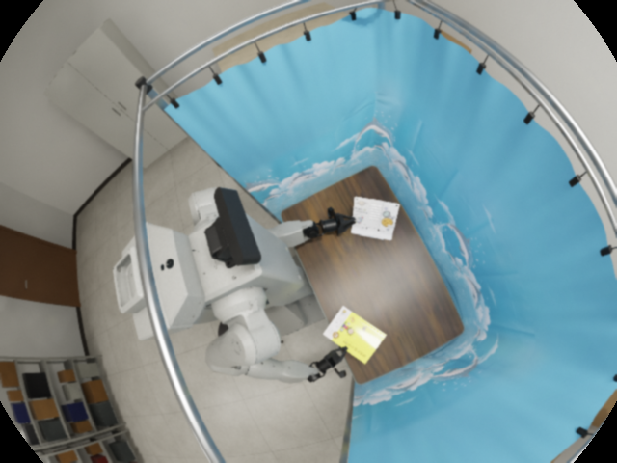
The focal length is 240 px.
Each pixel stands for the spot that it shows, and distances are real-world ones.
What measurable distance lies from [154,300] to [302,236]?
0.867 metres

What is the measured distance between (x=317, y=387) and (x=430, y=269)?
1.331 metres

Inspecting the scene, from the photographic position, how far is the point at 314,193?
4.320ft

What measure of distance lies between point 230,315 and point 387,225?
85.5cm

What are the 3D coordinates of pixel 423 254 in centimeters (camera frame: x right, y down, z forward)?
(57.2, 11.3, 111.0)

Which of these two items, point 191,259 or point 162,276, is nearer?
point 162,276

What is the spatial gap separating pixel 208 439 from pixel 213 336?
203.9cm

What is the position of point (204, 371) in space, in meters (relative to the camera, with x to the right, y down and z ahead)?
(-0.980, 1.326, 1.884)

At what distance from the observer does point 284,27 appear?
0.382 m

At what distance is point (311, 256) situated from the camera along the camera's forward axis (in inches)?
48.26

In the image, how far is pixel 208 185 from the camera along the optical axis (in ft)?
7.939

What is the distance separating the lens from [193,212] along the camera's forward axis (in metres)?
0.670

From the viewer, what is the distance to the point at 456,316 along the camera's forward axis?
98.9 centimetres

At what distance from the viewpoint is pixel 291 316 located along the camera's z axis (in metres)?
1.477

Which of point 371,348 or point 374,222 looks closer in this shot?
point 371,348

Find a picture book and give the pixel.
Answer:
(363, 336)

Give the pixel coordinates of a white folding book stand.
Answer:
[386,224]

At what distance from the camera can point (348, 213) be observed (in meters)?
1.247

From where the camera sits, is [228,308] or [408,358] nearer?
[228,308]
